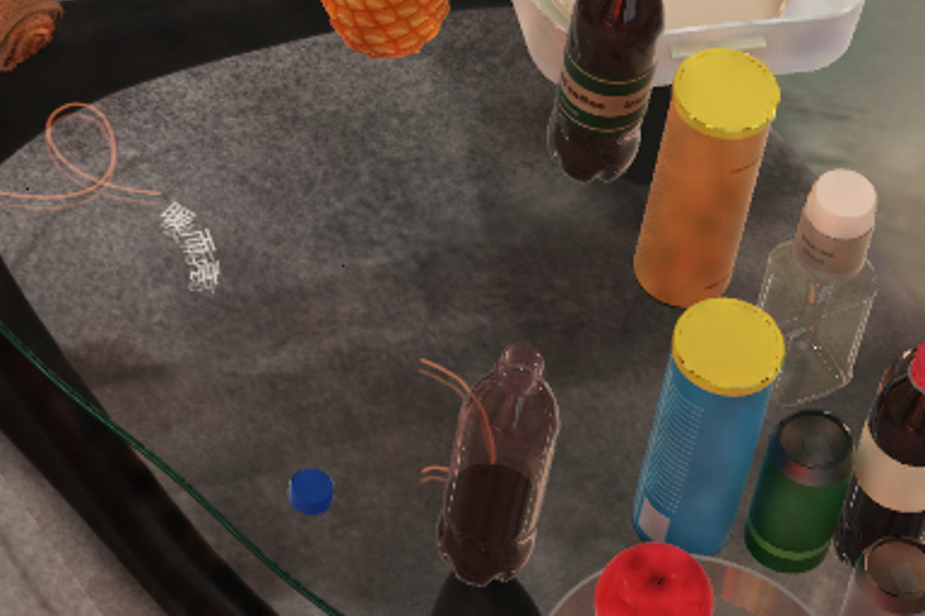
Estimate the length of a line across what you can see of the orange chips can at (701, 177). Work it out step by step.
Physical span ≈ 6.7 cm
Edges: (655, 166), (753, 191)
Apparent span = √((753 - 655)² + (191 - 166)²) = 101 px
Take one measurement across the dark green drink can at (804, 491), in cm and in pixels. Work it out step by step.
Physical span ≈ 5.7 cm
Edges: (757, 478), (842, 503)
Apparent span = √((842 - 757)² + (503 - 478)²) = 89 px
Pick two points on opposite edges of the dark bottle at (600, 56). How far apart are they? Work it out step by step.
Physical span ≈ 6.3 cm
Edges: (564, 49), (654, 68)
Apparent span = √((654 - 564)² + (68 - 49)²) = 92 px
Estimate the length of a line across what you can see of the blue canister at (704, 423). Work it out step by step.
Physical span ≈ 6.8 cm
Edges: (655, 412), (758, 437)
Apparent span = √((758 - 655)² + (437 - 412)²) = 106 px
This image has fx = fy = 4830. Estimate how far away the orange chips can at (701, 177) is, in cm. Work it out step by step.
Distance = focal length · physical span / apparent span = 4830 · 6.7 / 101 = 320.4 cm
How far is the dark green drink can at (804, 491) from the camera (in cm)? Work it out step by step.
Distance = focal length · physical span / apparent span = 4830 · 5.7 / 89 = 309.3 cm
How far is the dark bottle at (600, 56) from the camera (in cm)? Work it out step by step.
Distance = focal length · physical span / apparent span = 4830 · 6.3 / 92 = 330.8 cm
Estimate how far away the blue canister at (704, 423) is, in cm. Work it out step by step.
Distance = focal length · physical span / apparent span = 4830 · 6.8 / 106 = 309.8 cm
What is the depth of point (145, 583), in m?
3.572
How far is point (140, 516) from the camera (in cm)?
355.6
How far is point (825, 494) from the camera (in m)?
3.105
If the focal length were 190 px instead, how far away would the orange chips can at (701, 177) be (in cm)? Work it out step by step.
Distance = focal length · physical span / apparent span = 190 · 6.7 / 101 = 12.6 cm
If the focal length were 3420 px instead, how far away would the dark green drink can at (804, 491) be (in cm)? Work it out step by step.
Distance = focal length · physical span / apparent span = 3420 · 5.7 / 89 = 219.0 cm
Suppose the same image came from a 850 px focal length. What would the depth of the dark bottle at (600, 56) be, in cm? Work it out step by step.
Distance = focal length · physical span / apparent span = 850 · 6.3 / 92 = 58.2 cm
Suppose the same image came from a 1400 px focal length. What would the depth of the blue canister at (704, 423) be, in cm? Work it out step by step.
Distance = focal length · physical span / apparent span = 1400 · 6.8 / 106 = 89.8 cm
